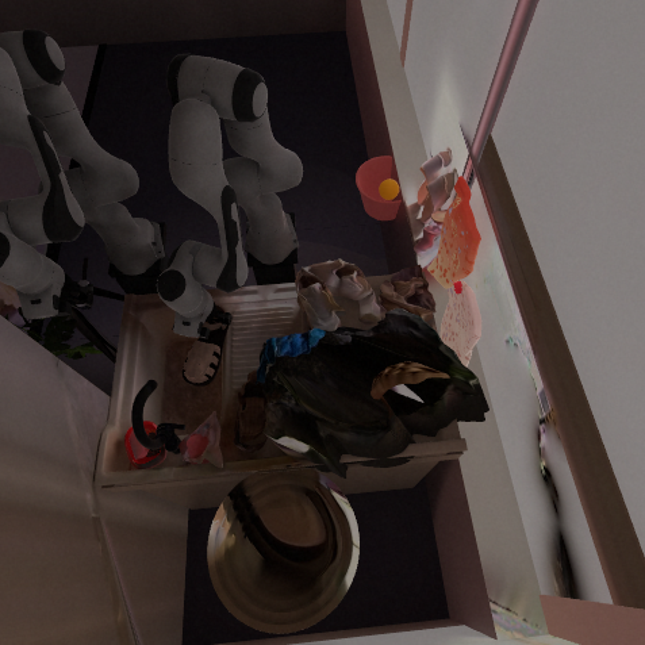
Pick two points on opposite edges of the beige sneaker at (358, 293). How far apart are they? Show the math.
Physical span ≈ 24.2 cm
Endpoints: (326, 262), (381, 316)
Span in pixels = √((381 - 326)² + (316 - 262)²) = 77 px
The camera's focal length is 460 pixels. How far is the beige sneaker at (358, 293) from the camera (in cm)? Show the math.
Depth = focal length × physical span / span in pixels = 460 × 24.2 / 77 = 144.6 cm
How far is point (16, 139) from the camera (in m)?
0.91
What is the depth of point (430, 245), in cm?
186.1
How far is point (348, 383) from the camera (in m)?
1.18
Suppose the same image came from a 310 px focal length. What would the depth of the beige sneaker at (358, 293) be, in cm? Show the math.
Depth = focal length × physical span / span in pixels = 310 × 24.2 / 77 = 97.4 cm
